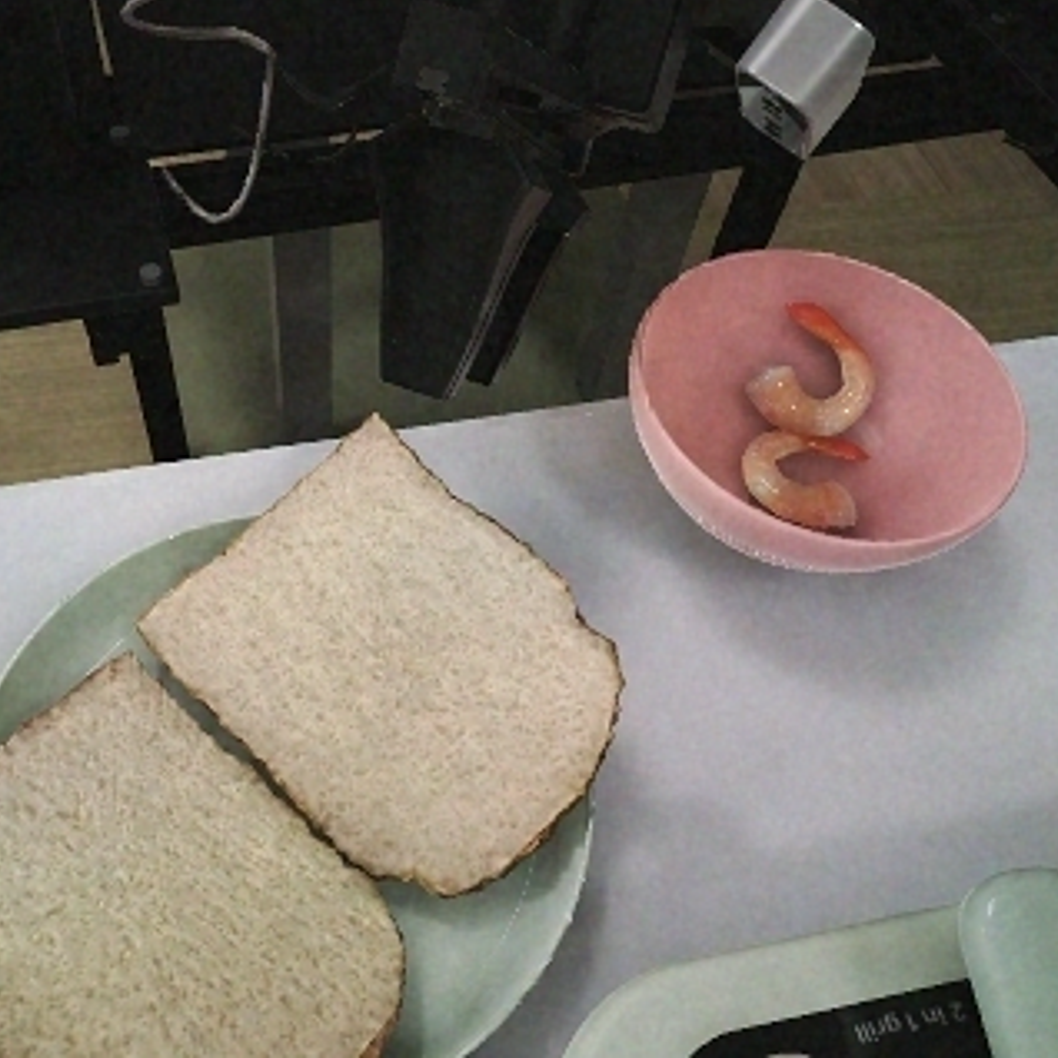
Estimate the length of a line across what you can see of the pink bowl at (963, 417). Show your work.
True size ≈ 13.5 cm
Opposite edges: (632, 410), (1024, 410)
Size in the image = 1024 - 632 = 392 px
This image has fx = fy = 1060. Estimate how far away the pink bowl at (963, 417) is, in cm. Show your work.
Depth = focal length * true size / size in the image = 1060 * 13.5 / 392 = 36.5 cm
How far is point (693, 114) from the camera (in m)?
0.60
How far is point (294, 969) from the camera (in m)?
0.27
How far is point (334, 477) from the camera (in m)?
0.34
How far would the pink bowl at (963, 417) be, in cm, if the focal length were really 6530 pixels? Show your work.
Depth = focal length * true size / size in the image = 6530 * 13.5 / 392 = 224.9 cm
